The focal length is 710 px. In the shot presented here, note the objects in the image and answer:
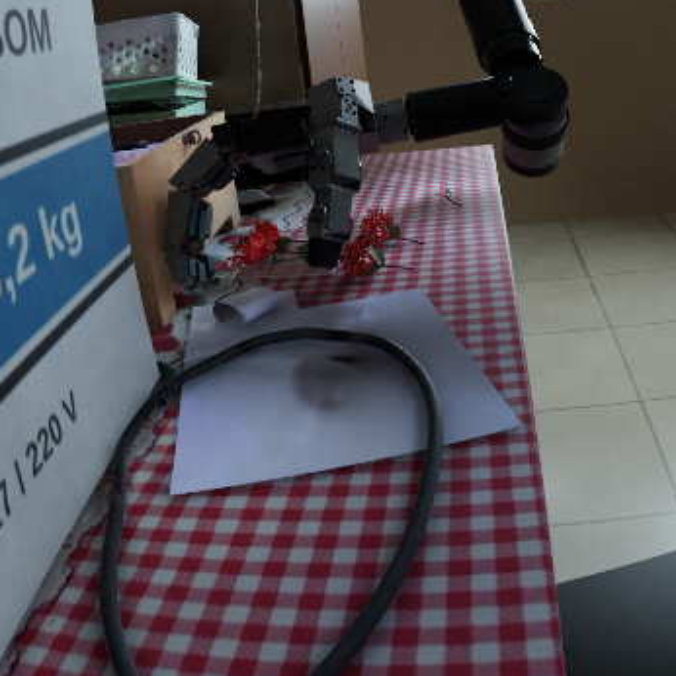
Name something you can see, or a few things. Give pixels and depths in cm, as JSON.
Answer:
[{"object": "white perforated basket", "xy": [178, 32], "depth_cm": 88.3}, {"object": "black cable", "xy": [421, 512], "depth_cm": 35.0}, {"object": "white paper sheet", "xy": [323, 411], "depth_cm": 46.9}]

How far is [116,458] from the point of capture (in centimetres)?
43.2

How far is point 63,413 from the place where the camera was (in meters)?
0.39

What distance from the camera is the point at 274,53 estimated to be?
1218 mm

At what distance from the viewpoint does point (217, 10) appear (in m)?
1.20

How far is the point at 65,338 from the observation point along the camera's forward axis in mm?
397

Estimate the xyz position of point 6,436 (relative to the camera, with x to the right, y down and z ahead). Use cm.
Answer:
(-16.2, 5.4, 32.6)

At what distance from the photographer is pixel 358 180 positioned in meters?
0.59

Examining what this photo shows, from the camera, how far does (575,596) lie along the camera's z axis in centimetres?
72.7

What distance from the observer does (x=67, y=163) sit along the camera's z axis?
40.6 cm

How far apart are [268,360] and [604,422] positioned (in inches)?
52.70

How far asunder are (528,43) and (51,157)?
0.53 meters

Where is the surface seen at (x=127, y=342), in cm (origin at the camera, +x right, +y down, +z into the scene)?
(-14.7, 0.7, 49.0)

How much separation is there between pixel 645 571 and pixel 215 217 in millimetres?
646
